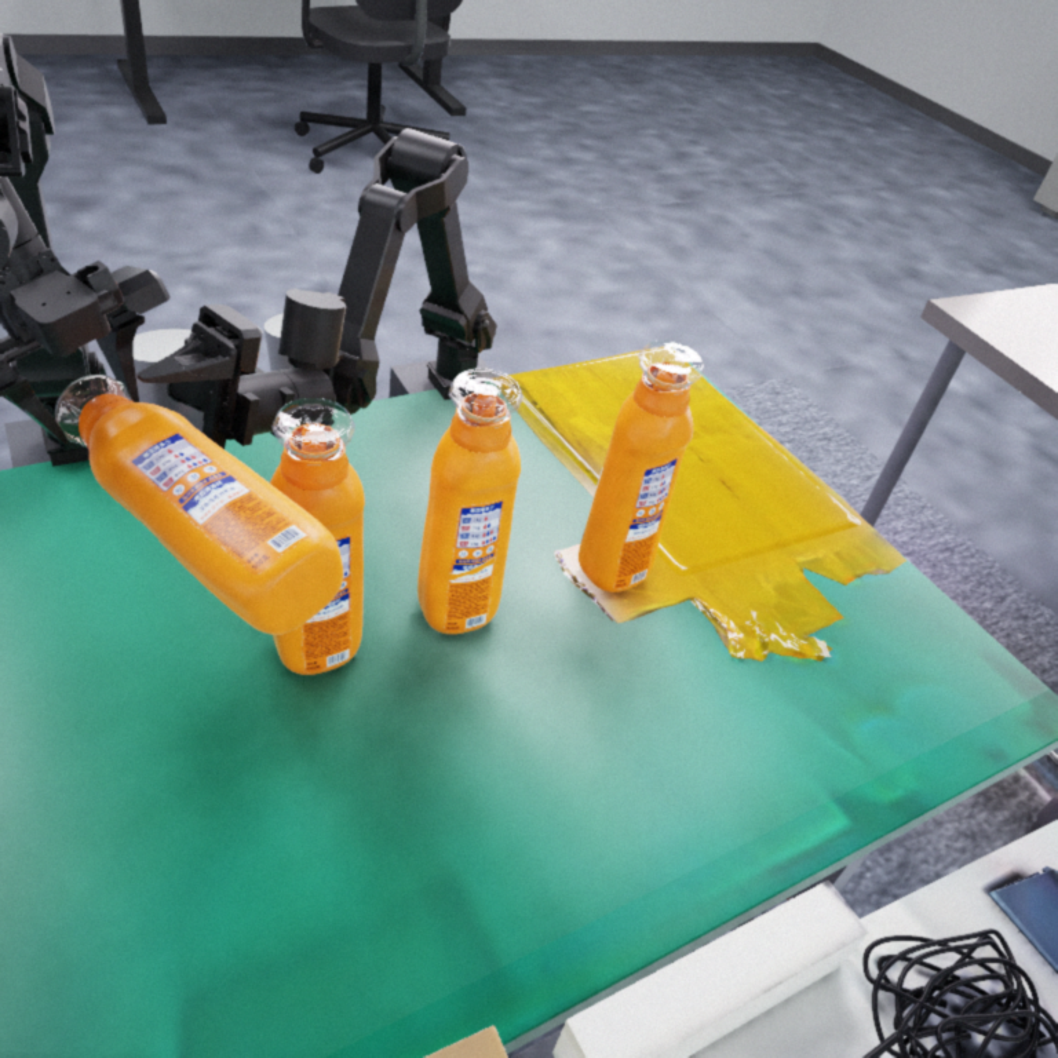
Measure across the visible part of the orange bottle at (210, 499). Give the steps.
Real size ~ 8.6 cm
Endpoints: (168, 550), (242, 462)
Size in pixels = sqrt((242 - 168)**2 + (550 - 462)**2) = 115 px
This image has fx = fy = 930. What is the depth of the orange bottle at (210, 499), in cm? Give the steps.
Distance = focal length * real size / size in pixels = 930 * 8.6 / 115 = 69.5 cm
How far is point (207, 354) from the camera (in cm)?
81.9
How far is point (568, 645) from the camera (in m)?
1.006
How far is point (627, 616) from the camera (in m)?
1.050
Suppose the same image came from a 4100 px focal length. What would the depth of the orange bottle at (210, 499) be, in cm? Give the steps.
Distance = focal length * real size / size in pixels = 4100 * 8.6 / 115 = 306.6 cm
